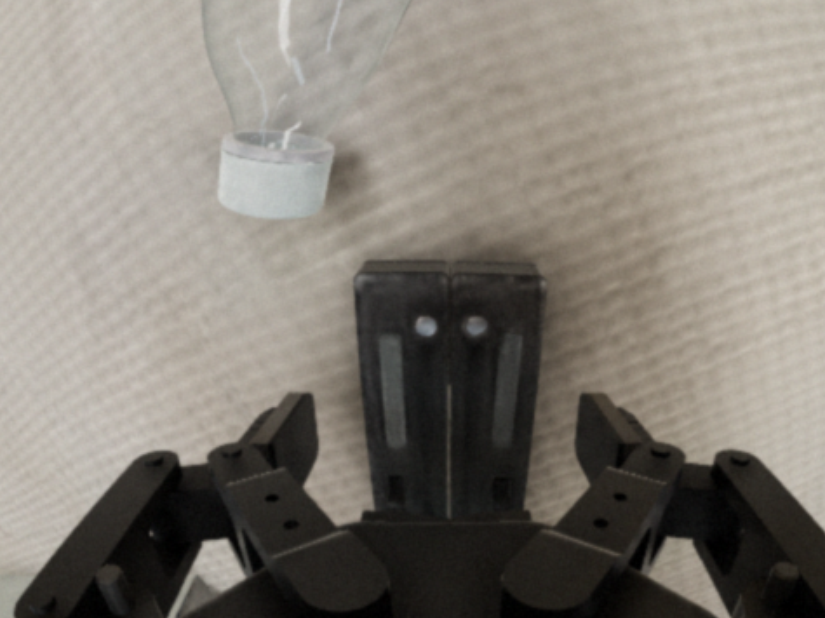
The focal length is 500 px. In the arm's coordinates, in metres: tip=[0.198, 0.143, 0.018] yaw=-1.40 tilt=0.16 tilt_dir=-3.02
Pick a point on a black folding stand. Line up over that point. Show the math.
Black folding stand: at (423, 430)
Spot straight below the gripper: (447, 390)
Error right in the image ≈ -0.008 m
Error up in the image ≈ -0.017 m
Image right, in the arm's axes = (cos(yaw), sin(yaw)) = (cos(-1.40), sin(-1.40)) = (0.170, -0.985)
Image up, in the arm's axes = (-sin(yaw), cos(yaw)) = (0.985, 0.170)
Move = error right · image right + error up · image up = -0.008 · (0.170, -0.985) + (-0.017) · (0.985, 0.170) = (-0.018, 0.005) m
Target = tip + move = (0.198, 0.143) + (-0.018, 0.005) = (0.180, 0.148) m
Length of the move = √((-0.018)² + 0.005²) = 0.019 m
Lined up to begin with (within 0.02 m)? 0.019 < 0.02, so yes
